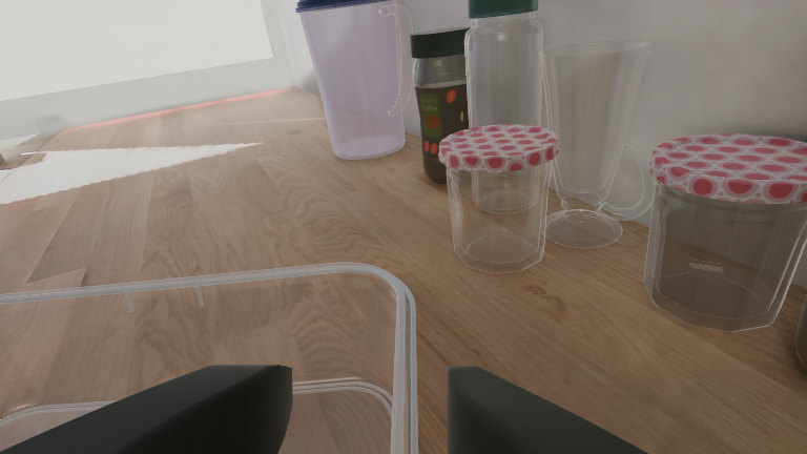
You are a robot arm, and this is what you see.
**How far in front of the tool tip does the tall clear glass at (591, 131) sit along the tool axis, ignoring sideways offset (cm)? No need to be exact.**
Around 20 centimeters

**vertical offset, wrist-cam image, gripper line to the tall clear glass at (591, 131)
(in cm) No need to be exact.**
Up: 12 centimeters

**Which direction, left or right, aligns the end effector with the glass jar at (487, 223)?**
Right

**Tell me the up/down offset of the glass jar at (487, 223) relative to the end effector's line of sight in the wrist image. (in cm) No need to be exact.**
Up: 5 centimeters

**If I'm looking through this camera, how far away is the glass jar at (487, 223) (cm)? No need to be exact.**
Around 31 centimeters

